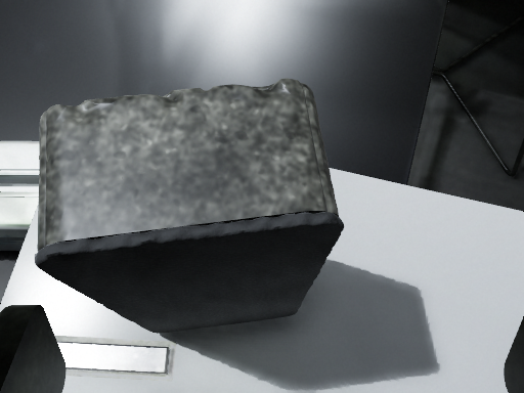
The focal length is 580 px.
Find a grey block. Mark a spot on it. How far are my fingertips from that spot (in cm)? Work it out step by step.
Where the fingertips would meet: at (282, 283), depth ≈ 11.9 cm
Grey block: at (110, 230), depth ≈ 9.1 cm
Ahead = object depth - fingertip depth = 9.1 - 11.9 = -2.8 cm
Right of the fingertips ≈ -2.8 cm
Down from the fingertips ≈ -1.2 cm
Straight-line distance = sqrt(ahead^2 + right^2 + down^2) = sqrt((-2.8)^2 + (-2.8)^2 + (-1.2)^2) = 4.1 cm
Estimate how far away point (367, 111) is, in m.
0.301
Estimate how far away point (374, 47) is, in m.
0.313
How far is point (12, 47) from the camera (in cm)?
32.1
